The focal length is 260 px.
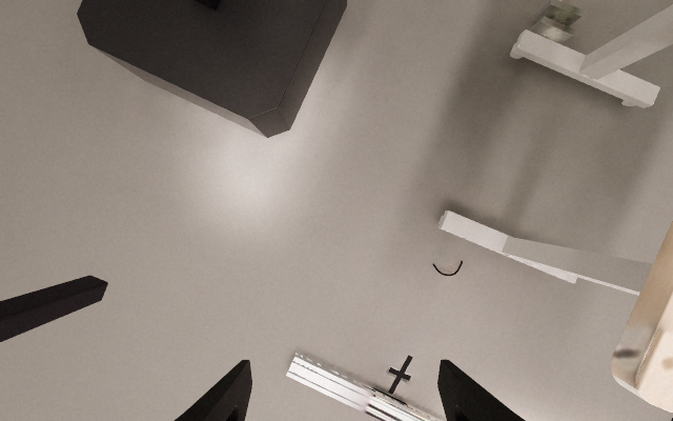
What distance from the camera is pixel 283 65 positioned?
712 millimetres

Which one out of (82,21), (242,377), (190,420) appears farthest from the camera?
(82,21)

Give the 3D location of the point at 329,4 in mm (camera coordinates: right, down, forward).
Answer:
(-20, -596, 745)

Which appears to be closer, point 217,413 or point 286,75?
point 217,413

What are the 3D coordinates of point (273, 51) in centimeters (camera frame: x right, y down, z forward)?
(-17.3, -44.0, 71.1)

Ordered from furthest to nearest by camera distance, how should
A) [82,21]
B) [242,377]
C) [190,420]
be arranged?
[82,21], [242,377], [190,420]

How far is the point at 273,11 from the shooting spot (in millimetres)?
708

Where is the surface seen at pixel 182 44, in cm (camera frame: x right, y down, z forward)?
(-42.4, -45.6, 70.9)

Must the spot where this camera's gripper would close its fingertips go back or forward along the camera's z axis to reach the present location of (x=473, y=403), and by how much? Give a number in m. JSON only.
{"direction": "back", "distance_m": 0.026}

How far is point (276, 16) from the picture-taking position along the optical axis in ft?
2.323

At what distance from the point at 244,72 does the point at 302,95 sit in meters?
0.216

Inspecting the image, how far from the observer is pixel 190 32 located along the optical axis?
2.322 feet

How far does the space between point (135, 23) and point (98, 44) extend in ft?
0.383

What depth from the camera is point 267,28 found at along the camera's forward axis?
27.91 inches

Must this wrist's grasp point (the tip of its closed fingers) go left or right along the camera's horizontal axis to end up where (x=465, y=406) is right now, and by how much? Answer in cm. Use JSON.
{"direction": "right", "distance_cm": 3.9}

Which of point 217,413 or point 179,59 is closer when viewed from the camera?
point 217,413

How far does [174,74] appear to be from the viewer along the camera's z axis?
2.331 ft

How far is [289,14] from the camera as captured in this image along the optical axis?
0.708m

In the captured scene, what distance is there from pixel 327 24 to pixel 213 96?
41.9 cm

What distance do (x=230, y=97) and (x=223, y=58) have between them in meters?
0.108

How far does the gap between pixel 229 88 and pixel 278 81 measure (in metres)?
0.136

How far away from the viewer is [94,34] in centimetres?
70.6

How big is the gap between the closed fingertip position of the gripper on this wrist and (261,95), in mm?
751

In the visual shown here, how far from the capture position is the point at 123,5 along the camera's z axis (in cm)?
70.5

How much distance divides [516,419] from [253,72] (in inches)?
32.52

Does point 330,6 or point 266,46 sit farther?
point 330,6

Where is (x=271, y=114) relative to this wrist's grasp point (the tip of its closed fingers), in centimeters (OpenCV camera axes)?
(-18.9, -34.3, 63.4)
